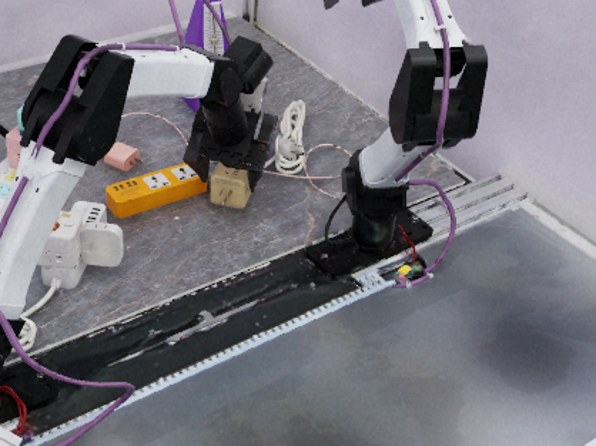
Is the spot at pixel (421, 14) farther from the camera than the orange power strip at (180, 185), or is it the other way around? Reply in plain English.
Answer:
That's the orange power strip at (180, 185).
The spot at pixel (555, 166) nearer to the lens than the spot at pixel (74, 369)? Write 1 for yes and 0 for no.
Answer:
0
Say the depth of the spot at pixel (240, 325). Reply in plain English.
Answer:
The depth is 1.27 m.
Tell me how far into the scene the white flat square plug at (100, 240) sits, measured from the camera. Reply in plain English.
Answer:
It's 1.29 m away.
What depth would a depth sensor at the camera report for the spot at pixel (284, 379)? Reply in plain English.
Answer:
It's roughly 1.20 m from the lens.
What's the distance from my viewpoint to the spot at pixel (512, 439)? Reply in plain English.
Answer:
I'd estimate 1.15 m.
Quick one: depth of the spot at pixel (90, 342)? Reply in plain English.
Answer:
1.23 m.
